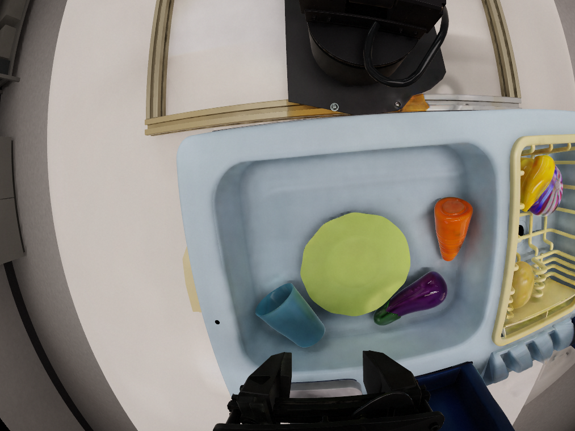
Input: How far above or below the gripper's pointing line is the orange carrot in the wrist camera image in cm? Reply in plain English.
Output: Target offset 9.2cm up.
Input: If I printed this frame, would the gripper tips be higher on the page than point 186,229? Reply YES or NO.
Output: NO.
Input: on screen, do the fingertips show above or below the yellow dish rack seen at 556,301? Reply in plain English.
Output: The fingertips appear below the yellow dish rack seen at 556,301 in the 2D image.
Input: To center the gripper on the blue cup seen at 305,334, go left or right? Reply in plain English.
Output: Hmm, left.
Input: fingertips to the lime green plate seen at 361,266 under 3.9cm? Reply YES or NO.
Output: NO.
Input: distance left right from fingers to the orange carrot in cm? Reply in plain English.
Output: It's 9.2cm to the right.
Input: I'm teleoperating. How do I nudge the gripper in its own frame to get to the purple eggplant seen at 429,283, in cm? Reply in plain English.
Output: The gripper should go 7.8cm to the right, 4.2cm up and 4.3cm forward.
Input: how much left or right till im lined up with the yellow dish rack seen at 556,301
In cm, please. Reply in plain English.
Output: About 20.3cm to the right, I think.
